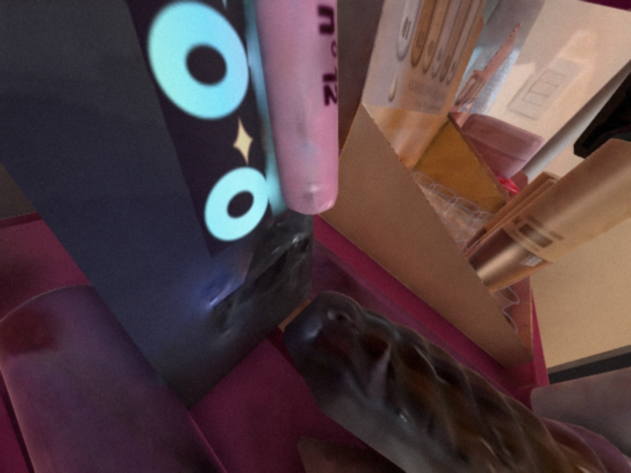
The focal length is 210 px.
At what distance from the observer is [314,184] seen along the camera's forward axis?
0.201ft

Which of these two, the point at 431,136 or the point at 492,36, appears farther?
the point at 492,36

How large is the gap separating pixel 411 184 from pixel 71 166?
134mm

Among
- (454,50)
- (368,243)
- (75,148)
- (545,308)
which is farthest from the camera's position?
(545,308)

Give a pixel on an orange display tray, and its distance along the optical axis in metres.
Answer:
(391, 217), 0.140 metres

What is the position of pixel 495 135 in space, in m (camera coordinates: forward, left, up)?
(0.290, -0.249, 0.140)

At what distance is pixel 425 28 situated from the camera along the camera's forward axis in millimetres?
141

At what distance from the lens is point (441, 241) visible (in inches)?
4.93

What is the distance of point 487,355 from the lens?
131 millimetres

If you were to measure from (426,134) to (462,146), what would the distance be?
5.4cm

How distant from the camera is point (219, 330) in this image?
0.253 ft

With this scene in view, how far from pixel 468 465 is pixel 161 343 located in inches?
3.61

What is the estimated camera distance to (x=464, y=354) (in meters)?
0.126

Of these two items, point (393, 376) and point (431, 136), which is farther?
point (431, 136)

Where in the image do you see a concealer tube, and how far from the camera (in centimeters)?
(489, 263), 11.7 centimeters

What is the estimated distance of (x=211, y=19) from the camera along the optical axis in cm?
4.5

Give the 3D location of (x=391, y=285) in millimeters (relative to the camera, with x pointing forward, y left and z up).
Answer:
(150, -54, -35)

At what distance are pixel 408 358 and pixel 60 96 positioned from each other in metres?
0.108

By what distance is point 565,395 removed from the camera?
9.8 cm
